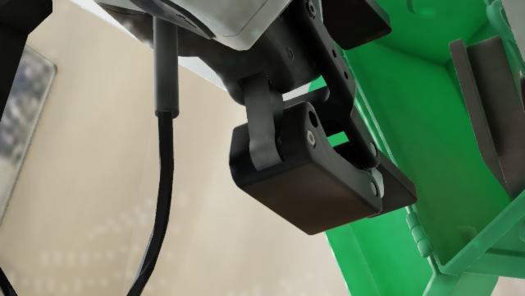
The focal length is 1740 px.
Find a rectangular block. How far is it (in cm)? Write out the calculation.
Location: (462, 58)
Edges: (455, 40), (499, 182)
Apparent size = √((499 − 455)² + (182 − 40)²) = 149 px
True size ≈ 6.1 cm
Depth = focal length × true size / apparent size = 1740 × 6.1 / 149 = 71.2 cm
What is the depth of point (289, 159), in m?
0.537
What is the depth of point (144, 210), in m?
2.052
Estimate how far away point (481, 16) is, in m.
0.785
